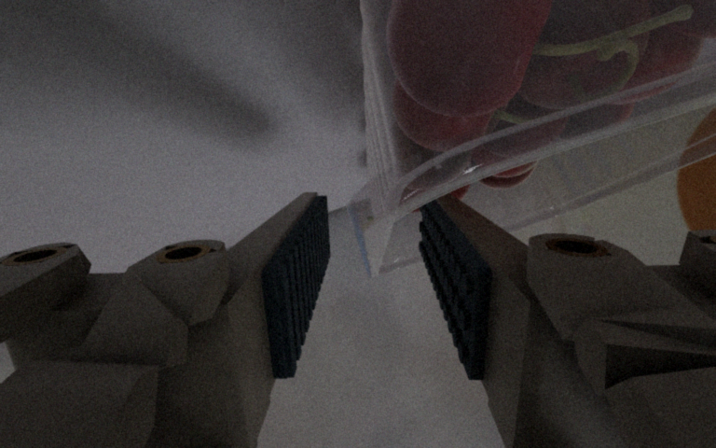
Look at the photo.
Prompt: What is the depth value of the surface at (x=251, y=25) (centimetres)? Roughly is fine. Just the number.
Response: 7

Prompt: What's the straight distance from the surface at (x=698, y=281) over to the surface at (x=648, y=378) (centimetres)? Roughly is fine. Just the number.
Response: 3

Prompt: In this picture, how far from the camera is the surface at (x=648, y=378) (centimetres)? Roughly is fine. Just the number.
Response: 2

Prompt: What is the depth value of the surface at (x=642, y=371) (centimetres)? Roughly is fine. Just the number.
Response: 2

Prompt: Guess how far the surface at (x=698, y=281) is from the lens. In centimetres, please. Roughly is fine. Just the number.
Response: 4

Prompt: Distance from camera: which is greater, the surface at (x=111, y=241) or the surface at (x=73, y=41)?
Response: surface at (x=111, y=241)

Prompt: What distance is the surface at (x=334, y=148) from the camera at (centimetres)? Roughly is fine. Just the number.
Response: 14

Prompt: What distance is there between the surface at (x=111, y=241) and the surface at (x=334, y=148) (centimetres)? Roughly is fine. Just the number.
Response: 11

